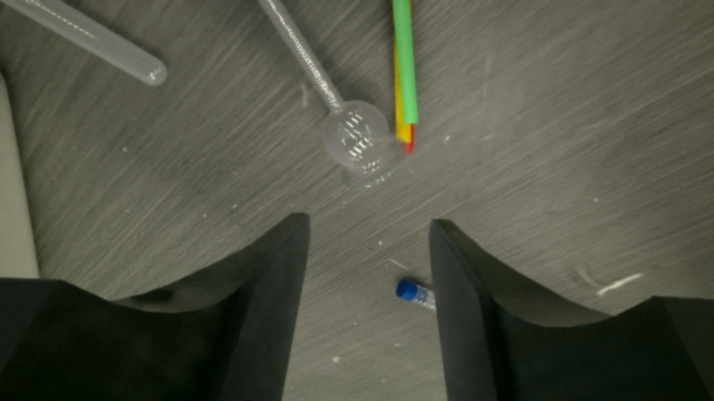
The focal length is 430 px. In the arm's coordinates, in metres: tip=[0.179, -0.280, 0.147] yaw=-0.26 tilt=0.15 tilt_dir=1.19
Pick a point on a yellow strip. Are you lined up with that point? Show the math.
Yellow strip: at (404, 129)
Where the gripper would land: (370, 123)
Offset right in the image ≈ 0.017 m
Offset up in the image ≈ -0.016 m
Image right, in the arm's axes = (cos(yaw), sin(yaw)) = (cos(-0.26), sin(-0.26)) = (0.966, -0.257)
Image up, in the arm's axes = (-sin(yaw), cos(yaw)) = (0.257, 0.966)
Move = offset right * image right + offset up * image up = 0.017 * (0.966, -0.257) + (-0.016) * (0.257, 0.966) = (0.012, -0.020) m
Goal = tip + move = (0.179, -0.280) + (0.012, -0.020) = (0.191, -0.300) m
Distance to move = sqrt(0.012^2 + (-0.020)^2) = 0.023 m
Lined up (within 0.02 m)? 0.023 >= 0.02, so no
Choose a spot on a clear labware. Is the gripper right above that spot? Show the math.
Clear labware: at (369, 156)
Where the gripper would land: (370, 123)
Offset right in the image ≈ 0.000 m
Offset up in the image ≈ -0.012 m
Image right, in the arm's axes = (cos(yaw), sin(yaw)) = (cos(-0.26), sin(-0.26)) = (0.966, -0.257)
Image up, in the arm's axes = (-sin(yaw), cos(yaw)) = (0.257, 0.966)
Move = offset right * image right + offset up * image up = 0.000 * (0.966, -0.257) + (-0.012) * (0.257, 0.966) = (-0.003, -0.012) m
Goal = tip + move = (0.179, -0.280) + (-0.003, -0.012) = (0.176, -0.292) m
Distance to move = sqrt((-0.003)^2 + (-0.012)^2) = 0.012 m
Lined up (within 0.02 m)? 0.012 < 0.02, so yes
